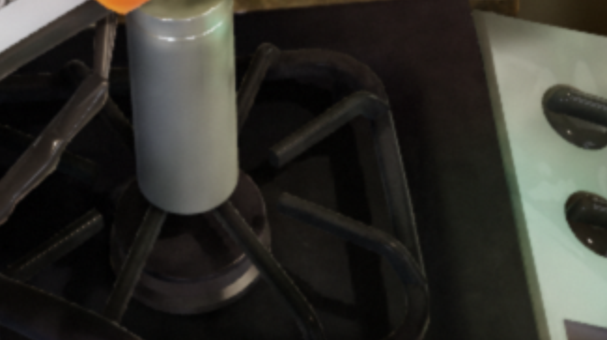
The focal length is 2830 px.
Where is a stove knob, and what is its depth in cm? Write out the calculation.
Pixel: (572, 120)
Edge pixels: (569, 143), (588, 93)
Apparent span = √((588 - 569)² + (143 - 93)²) = 53 px
Physical span ≈ 3.1 cm
Depth = focal length · physical span / apparent span = 2830 · 3.1 / 53 = 165.5 cm
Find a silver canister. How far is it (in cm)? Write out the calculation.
Pixel: (178, 127)
Edge pixels: (130, 85), (235, 81)
Apparent span = √((235 - 130)² + (85 - 81)²) = 105 px
Physical span ≈ 5.3 cm
Depth = focal length · physical span / apparent span = 2830 · 5.3 / 105 = 142.8 cm
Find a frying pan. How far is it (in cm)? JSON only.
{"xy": [71, 320], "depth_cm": 138.0}
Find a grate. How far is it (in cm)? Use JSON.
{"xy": [359, 81], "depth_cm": 158.2}
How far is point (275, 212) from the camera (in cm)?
156.5
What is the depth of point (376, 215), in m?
1.57
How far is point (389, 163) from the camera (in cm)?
153.9
